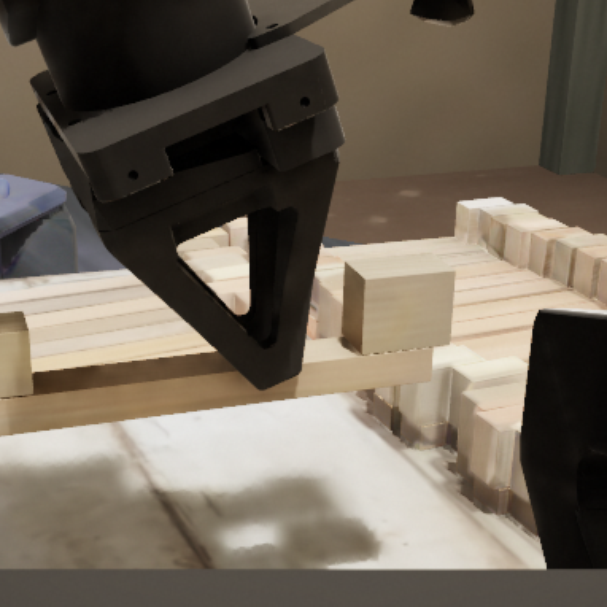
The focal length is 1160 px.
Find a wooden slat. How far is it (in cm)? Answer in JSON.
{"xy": [197, 385], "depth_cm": 34.6}
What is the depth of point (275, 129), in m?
0.278
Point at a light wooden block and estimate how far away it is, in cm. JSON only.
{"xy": [382, 323], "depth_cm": 35.5}
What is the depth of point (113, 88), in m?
0.293
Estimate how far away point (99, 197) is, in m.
0.276
